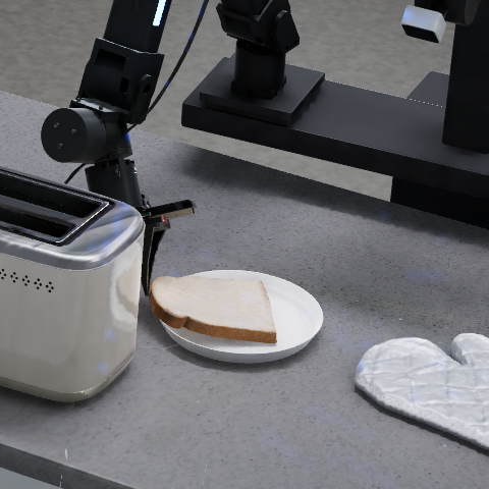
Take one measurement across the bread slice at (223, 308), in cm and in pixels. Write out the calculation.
Physical span ≈ 14.0 cm
Endpoints: (148, 303), (271, 312)
Span in the image = √((271 - 148)² + (312 - 303)²) = 123 px
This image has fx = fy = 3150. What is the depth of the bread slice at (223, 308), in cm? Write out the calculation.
Distance from the camera = focal length × physical span / span in the image = 3150 × 14.0 / 123 = 358.5 cm
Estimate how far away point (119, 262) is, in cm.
332.9
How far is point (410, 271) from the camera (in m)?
3.68
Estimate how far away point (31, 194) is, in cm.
343.8
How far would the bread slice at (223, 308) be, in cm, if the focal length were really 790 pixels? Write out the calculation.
Distance from the camera = focal length × physical span / span in the image = 790 × 14.0 / 123 = 89.9 cm
